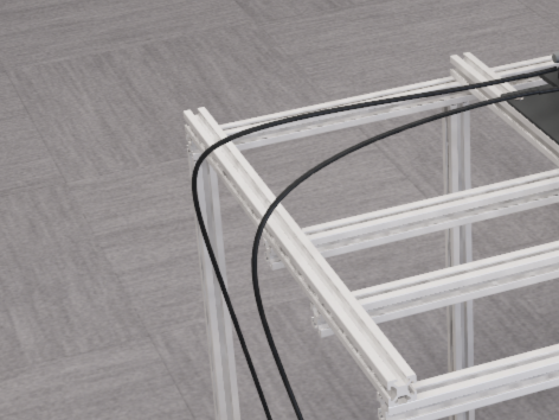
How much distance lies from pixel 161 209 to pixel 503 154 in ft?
1.84

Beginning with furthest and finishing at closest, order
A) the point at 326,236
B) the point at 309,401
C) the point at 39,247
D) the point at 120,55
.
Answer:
the point at 120,55 → the point at 39,247 → the point at 309,401 → the point at 326,236

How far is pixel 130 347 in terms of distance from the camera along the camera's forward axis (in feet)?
7.30

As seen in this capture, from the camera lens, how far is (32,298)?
92.80 inches

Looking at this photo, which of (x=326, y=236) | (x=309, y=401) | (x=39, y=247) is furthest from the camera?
(x=39, y=247)

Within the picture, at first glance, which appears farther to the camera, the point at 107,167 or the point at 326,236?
the point at 107,167

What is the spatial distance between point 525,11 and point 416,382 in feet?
7.30

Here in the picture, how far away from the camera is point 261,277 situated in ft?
7.76

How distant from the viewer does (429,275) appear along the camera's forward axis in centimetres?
120.1

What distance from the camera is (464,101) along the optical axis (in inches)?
59.33

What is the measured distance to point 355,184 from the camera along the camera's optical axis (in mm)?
2599

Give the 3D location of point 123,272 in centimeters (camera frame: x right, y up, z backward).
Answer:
(-22.7, -9.1, -240.5)

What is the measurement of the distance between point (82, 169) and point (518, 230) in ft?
2.43

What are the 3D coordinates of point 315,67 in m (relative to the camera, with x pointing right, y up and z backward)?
(0.066, 0.262, -3.021)

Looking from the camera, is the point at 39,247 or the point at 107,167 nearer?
the point at 39,247

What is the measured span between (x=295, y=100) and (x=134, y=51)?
40.8 cm

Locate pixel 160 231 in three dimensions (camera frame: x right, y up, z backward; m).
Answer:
(-0.181, -0.033, -2.505)

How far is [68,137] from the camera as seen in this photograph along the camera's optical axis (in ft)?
9.27

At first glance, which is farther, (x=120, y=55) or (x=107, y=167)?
(x=120, y=55)

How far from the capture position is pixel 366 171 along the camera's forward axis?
2.64m

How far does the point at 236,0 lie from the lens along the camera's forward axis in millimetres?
3348

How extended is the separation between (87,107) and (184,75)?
0.20 metres

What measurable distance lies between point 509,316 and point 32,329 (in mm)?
657
